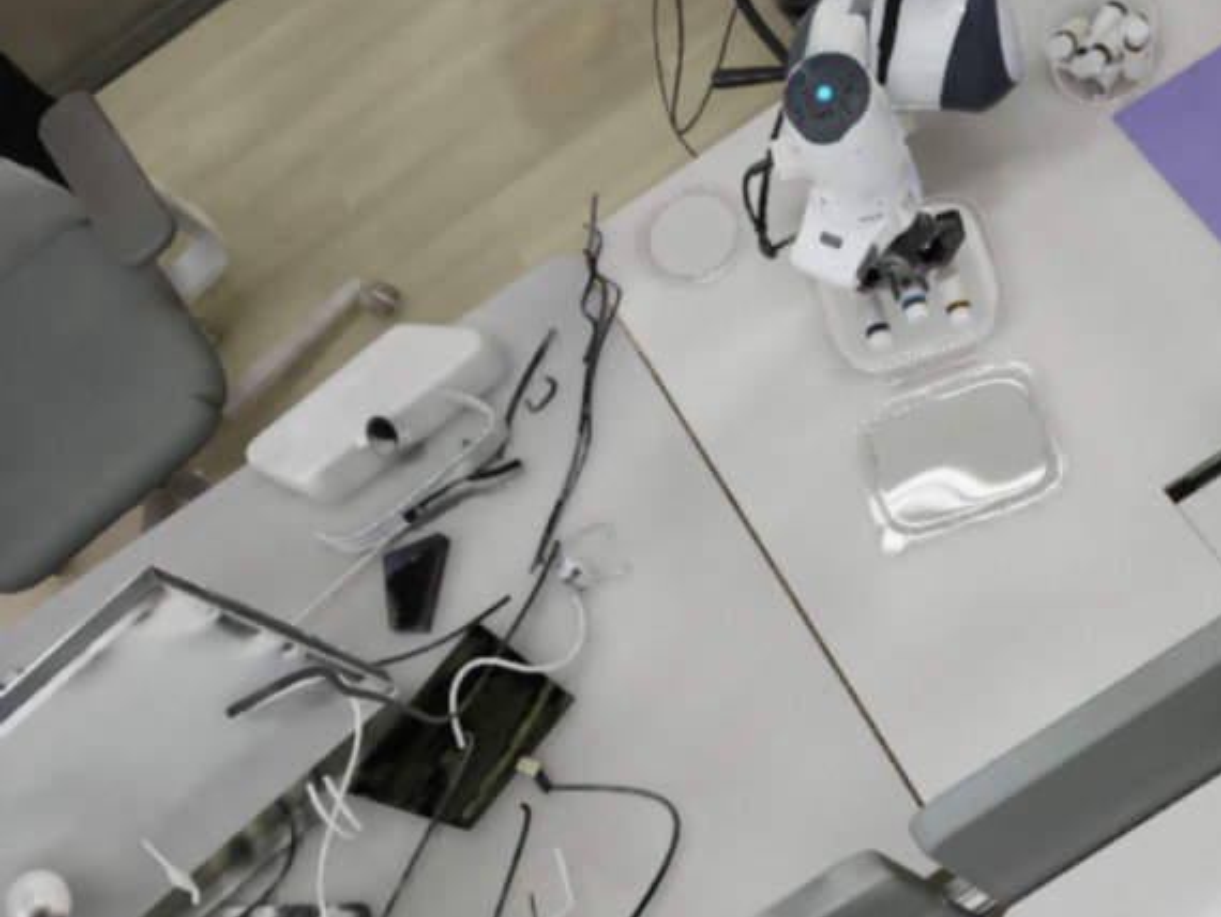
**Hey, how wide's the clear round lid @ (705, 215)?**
0.12m.

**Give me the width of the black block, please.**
0.06m.

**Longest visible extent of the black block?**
0.10m.

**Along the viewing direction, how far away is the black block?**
1.54m.

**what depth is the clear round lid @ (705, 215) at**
1.61m.

